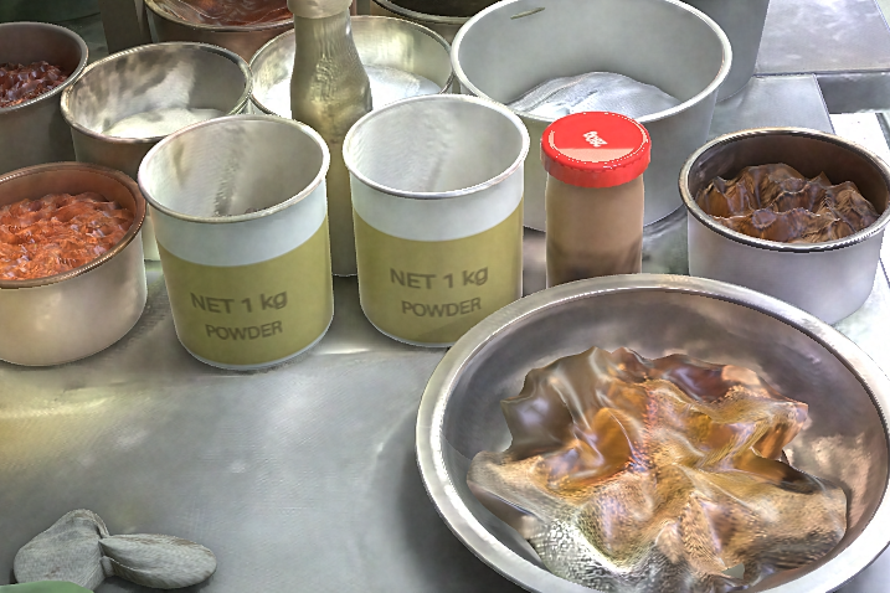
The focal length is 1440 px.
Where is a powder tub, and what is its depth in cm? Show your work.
Location: (219, 191)
Edge pixels: (232, 114), (239, 369)
Apparent size = √((239 - 232)² + (369 - 114)²) = 255 px
Actual size ≈ 16.6 cm
Depth = focal length × actual size / apparent size = 1440 × 16.6 / 255 = 93.7 cm
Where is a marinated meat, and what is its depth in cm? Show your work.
Location: (600, 479)
Edge pixels: (469, 469), (800, 469)
Apparent size = 800 - 469 = 331 px
Actual size ≈ 18.4 cm
Depth = focal length × actual size / apparent size = 1440 × 18.4 / 331 = 80.0 cm
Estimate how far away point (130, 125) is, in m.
1.09
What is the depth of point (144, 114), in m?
1.10
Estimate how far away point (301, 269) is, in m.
0.89
